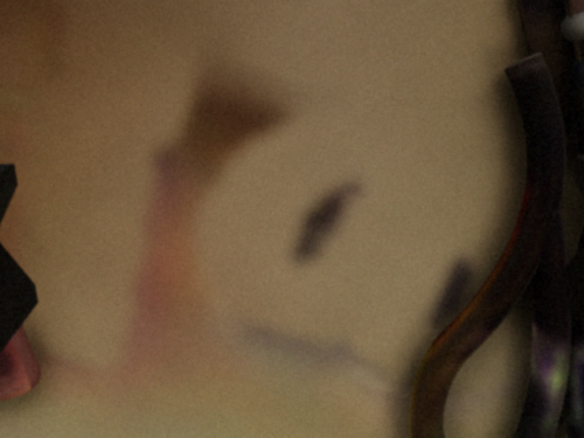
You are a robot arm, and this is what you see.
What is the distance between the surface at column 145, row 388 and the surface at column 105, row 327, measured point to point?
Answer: 2.2 cm
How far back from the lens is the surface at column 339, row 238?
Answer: 18.3 cm
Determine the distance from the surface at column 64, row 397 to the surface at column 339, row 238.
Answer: 9.3 cm
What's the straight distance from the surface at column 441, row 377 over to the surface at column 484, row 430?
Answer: 3.1 cm
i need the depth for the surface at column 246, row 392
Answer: 19.1 cm
